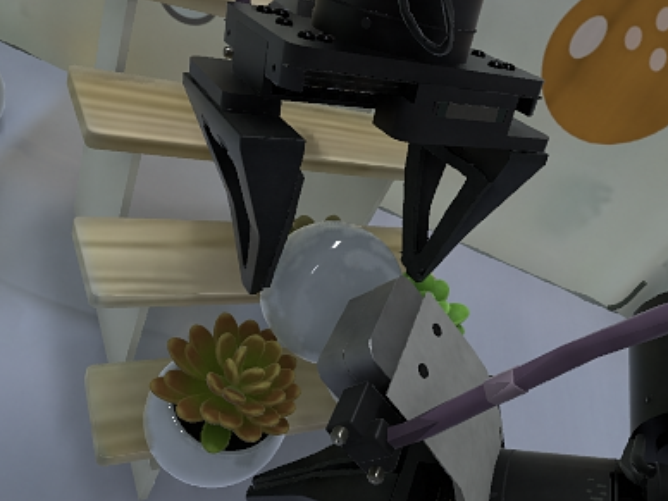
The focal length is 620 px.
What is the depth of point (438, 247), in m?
0.268
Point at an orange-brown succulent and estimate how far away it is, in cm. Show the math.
Position in the image: (197, 395)
Endpoints: (193, 485), (248, 320)
Apparent size = sqrt((248 - 193)**2 + (485 - 320)**2) = 174 px
Physical size ~ 7.6 cm
Distance from the camera = focal length * physical size / apparent size = 620 * 7.6 / 174 = 27.1 cm
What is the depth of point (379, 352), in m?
0.184
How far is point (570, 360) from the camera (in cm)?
13.9
